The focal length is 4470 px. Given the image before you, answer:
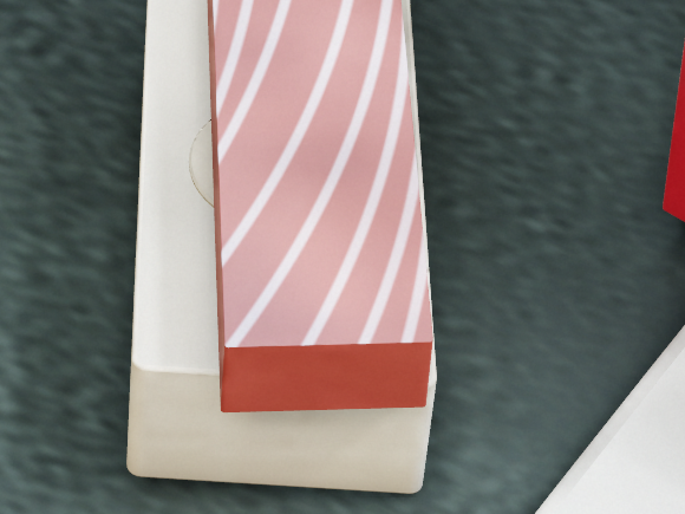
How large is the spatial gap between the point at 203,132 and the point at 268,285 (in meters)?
0.04

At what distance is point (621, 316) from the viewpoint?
582mm

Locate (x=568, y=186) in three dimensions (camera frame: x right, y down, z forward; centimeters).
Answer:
(3.0, -0.9, 59.6)

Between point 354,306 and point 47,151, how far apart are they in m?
0.07

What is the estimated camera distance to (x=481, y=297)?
583 mm

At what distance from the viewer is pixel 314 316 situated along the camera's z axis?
534 millimetres

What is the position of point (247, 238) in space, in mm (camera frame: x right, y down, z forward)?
(-12, -2, 541)

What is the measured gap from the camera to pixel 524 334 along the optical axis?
579 mm

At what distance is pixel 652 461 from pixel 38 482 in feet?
0.25

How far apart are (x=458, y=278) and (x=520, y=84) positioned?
0.117ft

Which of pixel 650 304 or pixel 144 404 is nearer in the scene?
pixel 144 404

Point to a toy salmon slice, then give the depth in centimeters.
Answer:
(354, 310), 53.5 centimeters

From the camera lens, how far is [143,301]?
54.9 centimetres

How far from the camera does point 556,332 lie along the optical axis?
580 millimetres

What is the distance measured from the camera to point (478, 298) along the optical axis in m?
0.58

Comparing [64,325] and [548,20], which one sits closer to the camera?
[64,325]

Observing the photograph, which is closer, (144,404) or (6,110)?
(144,404)

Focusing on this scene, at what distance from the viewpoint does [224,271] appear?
53.8 cm
